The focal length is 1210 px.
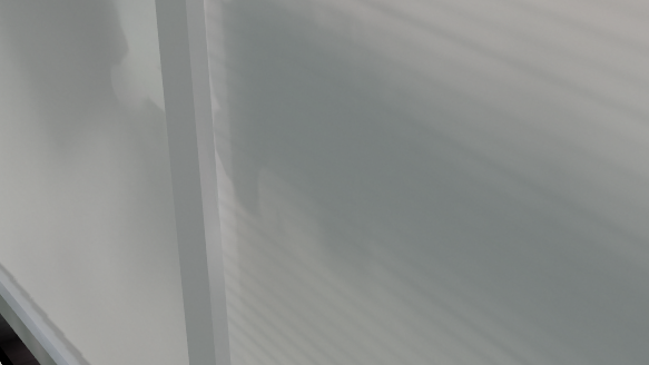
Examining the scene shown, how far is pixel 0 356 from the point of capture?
2.468 metres

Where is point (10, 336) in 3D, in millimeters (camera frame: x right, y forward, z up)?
(-638, 2476, -313)

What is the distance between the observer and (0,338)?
2470mm

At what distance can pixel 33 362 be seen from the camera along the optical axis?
2390mm

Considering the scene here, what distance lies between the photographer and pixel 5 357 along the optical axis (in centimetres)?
243.5

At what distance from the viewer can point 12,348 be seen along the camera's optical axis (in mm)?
2435

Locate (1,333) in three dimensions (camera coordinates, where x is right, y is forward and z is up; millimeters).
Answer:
(-660, 2489, -308)

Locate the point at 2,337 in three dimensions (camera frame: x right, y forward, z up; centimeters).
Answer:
(-65.3, 247.4, -31.5)

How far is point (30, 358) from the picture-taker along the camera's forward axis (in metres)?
2.401

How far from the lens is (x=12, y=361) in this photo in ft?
7.861

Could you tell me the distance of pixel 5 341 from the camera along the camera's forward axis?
2.462 m

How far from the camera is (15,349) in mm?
2432
